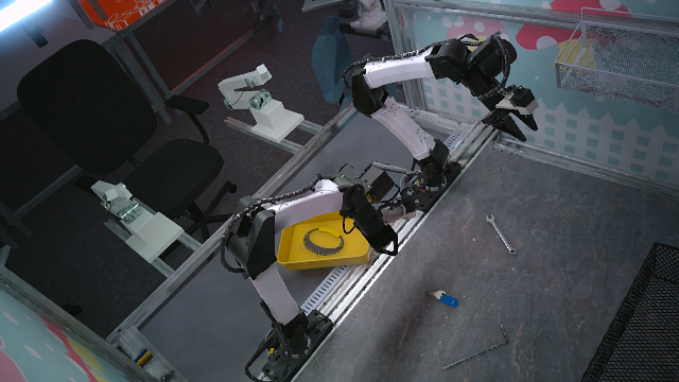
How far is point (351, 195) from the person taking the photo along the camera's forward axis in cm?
103.5

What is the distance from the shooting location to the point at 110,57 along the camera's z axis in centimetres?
227.9

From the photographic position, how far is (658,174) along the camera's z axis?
129.4 cm

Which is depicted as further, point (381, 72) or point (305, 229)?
point (305, 229)

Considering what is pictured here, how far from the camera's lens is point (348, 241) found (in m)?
1.405

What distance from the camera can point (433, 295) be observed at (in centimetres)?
121.2

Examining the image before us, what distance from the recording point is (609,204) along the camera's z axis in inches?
49.18

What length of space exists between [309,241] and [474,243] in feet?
1.557

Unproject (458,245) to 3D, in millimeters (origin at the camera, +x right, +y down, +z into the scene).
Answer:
(318, 145, 1293)

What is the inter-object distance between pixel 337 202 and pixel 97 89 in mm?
1736

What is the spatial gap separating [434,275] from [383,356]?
0.247m

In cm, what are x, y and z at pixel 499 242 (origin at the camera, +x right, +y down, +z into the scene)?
(41.6, 13.4, 126.5)

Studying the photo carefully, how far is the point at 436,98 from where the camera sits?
1.651 m

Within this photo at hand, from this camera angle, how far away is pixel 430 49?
43.59 inches

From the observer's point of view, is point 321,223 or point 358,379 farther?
point 321,223

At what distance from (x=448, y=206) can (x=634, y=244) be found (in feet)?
1.524

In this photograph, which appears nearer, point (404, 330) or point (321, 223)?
point (404, 330)
